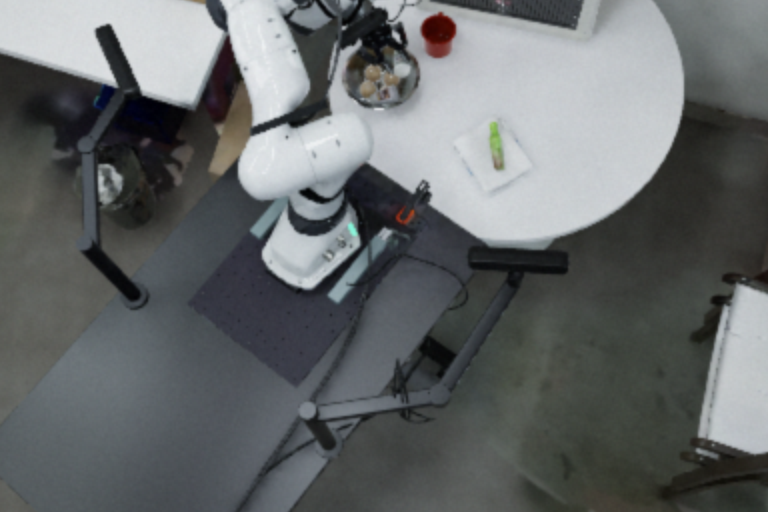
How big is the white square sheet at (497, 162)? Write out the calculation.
Physical size ≈ 17.5 cm
Opposite edges: (475, 128), (512, 185)
Apparent size = √((512 − 475)² + (185 − 128)²) = 68 px
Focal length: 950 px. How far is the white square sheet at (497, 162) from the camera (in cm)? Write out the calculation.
Distance from the camera = focal length × physical size ÷ apparent size = 950 × 17.5 ÷ 68 = 244.5 cm
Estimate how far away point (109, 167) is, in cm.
296.9
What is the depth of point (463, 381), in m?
2.934
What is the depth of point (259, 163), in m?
1.684
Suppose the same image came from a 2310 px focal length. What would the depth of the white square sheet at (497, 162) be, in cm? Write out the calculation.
Distance from the camera = focal length × physical size ÷ apparent size = 2310 × 17.5 ÷ 68 = 594.5 cm
